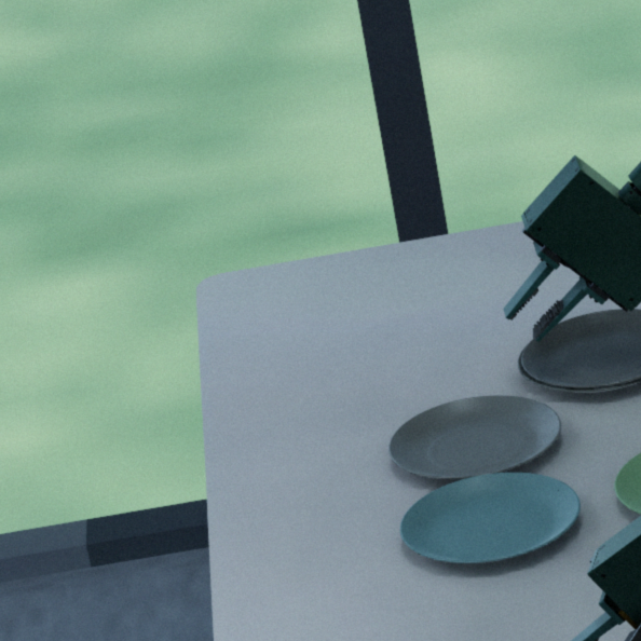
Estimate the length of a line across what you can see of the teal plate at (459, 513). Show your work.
Real size: about 18.3 cm
Edges: (400, 535), (579, 499)
Size in the image = sqrt((579 - 400)^2 + (535 - 499)^2) = 183 px
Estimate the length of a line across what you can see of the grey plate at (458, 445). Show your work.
Real size: about 18.3 cm
Edges: (388, 452), (561, 421)
Size in the image = sqrt((561 - 388)^2 + (452 - 421)^2) = 176 px
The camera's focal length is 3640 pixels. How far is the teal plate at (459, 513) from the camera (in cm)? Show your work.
Depth = focal length * real size / size in the image = 3640 * 18.3 / 183 = 364.0 cm
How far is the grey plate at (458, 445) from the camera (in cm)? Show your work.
Depth = focal length * real size / size in the image = 3640 * 18.3 / 176 = 378.5 cm
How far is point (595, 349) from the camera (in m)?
3.969
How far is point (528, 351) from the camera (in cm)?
396.5
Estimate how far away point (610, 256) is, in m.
3.811
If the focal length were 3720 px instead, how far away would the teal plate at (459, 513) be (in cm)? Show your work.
Depth = focal length * real size / size in the image = 3720 * 18.3 / 183 = 372.0 cm
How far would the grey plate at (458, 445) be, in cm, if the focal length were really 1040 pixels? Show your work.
Depth = focal length * real size / size in the image = 1040 * 18.3 / 176 = 108.1 cm
